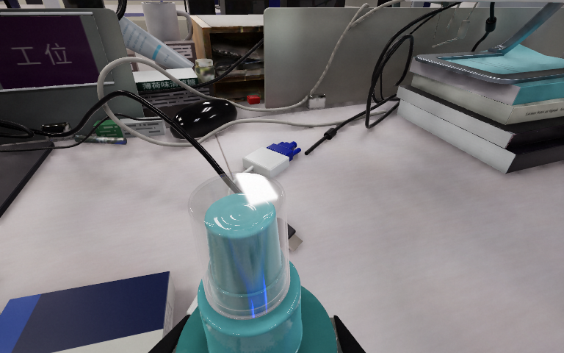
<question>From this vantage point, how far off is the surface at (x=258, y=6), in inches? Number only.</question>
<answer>29.9</answer>
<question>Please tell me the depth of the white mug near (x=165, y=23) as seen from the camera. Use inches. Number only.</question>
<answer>20.7</answer>
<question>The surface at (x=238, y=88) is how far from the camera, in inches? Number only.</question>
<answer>23.5</answer>
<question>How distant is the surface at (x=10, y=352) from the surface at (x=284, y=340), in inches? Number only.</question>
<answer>7.3</answer>
